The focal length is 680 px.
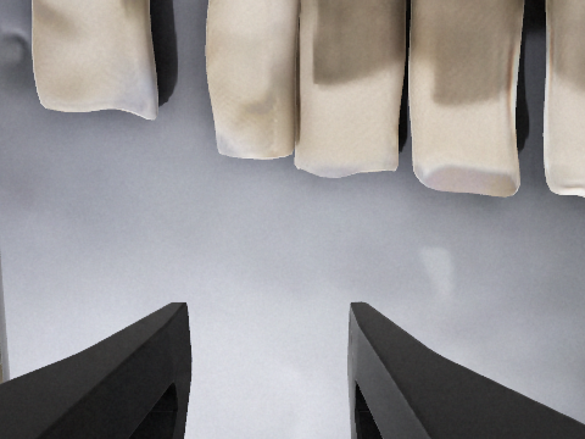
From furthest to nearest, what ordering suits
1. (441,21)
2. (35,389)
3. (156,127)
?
1. (156,127)
2. (441,21)
3. (35,389)

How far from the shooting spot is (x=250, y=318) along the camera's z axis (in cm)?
19.6

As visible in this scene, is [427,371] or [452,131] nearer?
[427,371]

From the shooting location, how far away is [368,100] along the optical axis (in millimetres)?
171

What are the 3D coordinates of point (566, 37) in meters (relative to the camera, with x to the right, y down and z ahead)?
(0.066, -0.044, 0.165)

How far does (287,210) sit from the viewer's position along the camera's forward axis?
0.190 m

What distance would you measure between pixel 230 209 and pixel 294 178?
20mm

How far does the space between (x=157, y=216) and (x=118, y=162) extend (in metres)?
0.018

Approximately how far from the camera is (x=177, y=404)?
0.106m

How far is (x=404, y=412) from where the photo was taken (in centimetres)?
6.7

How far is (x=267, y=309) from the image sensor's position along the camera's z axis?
0.195 m

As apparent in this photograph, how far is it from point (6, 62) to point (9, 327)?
0.243 feet

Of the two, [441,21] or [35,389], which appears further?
[441,21]

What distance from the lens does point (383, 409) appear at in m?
0.079

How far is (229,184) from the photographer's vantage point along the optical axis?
189mm

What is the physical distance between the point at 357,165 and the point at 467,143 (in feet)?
0.091

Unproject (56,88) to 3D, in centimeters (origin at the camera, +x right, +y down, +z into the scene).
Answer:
(-5.8, -3.2, 17.0)
